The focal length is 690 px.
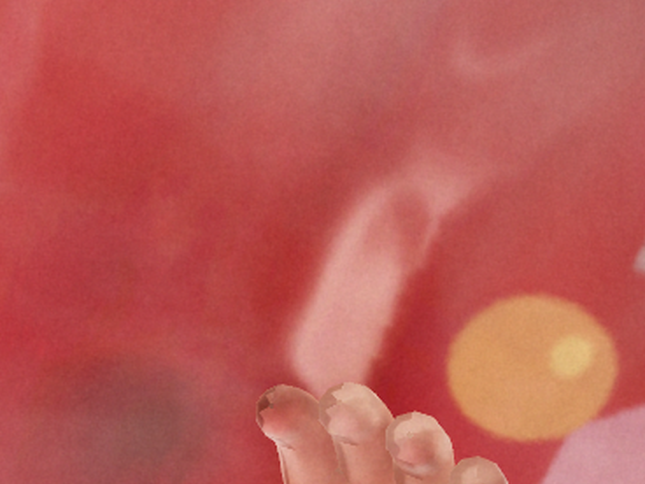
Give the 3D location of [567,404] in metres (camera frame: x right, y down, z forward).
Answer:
(0.043, 0.028, 0.121)

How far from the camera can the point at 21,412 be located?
0.340ft

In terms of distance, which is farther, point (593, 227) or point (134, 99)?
point (593, 227)

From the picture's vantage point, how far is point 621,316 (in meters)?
0.115

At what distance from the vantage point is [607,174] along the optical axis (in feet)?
0.353

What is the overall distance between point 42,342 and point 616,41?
94mm

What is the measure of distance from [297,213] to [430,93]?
28mm

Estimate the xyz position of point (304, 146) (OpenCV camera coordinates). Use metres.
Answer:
(-0.003, -0.015, 0.107)

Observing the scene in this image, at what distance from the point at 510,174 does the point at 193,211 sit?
0.164 ft

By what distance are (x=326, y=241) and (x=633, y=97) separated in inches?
2.06

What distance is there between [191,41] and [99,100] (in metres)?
0.014

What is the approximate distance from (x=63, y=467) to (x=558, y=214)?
90mm

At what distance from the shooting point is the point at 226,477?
13.1 cm

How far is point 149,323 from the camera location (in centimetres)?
11.0

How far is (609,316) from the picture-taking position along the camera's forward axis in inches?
4.52

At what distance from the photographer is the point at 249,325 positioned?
4.64 inches

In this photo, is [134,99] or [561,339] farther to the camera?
[561,339]

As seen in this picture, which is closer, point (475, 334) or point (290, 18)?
point (290, 18)

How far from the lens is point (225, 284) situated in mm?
113

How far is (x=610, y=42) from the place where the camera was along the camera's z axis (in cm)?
10.1

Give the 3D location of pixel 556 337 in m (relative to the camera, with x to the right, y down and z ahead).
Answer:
(0.040, 0.016, 0.117)
